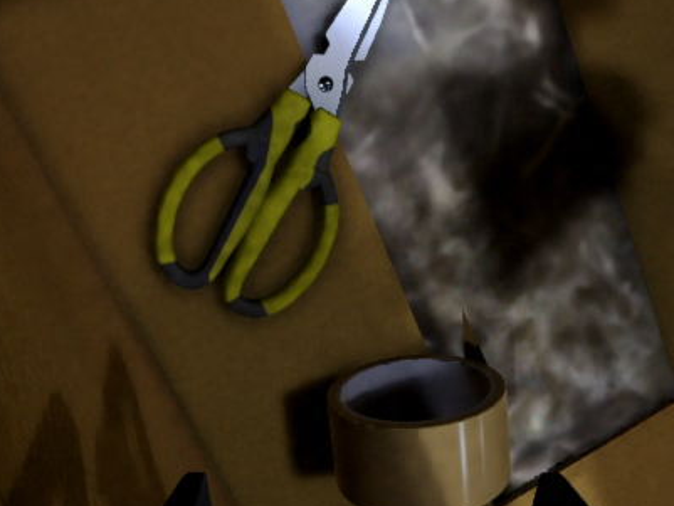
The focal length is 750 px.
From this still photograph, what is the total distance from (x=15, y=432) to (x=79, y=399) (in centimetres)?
6.2

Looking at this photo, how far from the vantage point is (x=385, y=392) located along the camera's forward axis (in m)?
0.423

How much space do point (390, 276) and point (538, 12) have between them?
0.548ft

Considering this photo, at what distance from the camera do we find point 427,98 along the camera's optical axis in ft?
1.340

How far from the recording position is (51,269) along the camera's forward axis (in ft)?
0.852

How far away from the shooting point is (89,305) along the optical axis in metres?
0.298

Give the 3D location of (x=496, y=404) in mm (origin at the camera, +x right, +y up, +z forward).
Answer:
(76, -72, 357)

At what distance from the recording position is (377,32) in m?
0.394

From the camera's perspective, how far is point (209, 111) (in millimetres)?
375

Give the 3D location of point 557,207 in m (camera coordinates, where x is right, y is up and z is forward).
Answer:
(0.130, 0.027, 0.443)

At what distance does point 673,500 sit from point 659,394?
0.074 meters

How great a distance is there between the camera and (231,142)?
0.368m

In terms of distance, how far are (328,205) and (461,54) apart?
0.367 ft

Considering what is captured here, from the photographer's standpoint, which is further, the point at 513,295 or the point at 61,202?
the point at 513,295

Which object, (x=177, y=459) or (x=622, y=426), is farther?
(x=622, y=426)

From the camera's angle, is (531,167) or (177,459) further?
(531,167)

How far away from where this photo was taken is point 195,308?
1.286 ft

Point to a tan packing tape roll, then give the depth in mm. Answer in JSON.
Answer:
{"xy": [449, 463], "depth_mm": 346}
